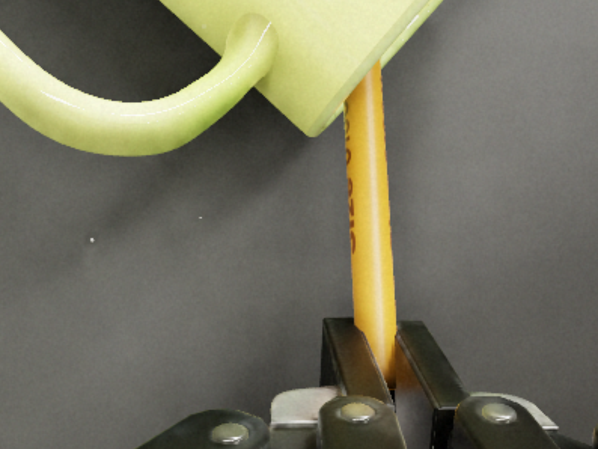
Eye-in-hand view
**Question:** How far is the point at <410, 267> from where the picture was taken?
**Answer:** 21.0 cm

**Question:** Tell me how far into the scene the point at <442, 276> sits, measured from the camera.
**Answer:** 21.1 cm

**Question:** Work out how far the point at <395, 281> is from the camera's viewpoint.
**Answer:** 20.9 cm

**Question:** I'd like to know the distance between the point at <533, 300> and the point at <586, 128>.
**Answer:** 4.4 cm

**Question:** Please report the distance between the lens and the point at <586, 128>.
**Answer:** 22.0 cm

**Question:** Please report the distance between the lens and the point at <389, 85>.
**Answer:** 21.4 cm

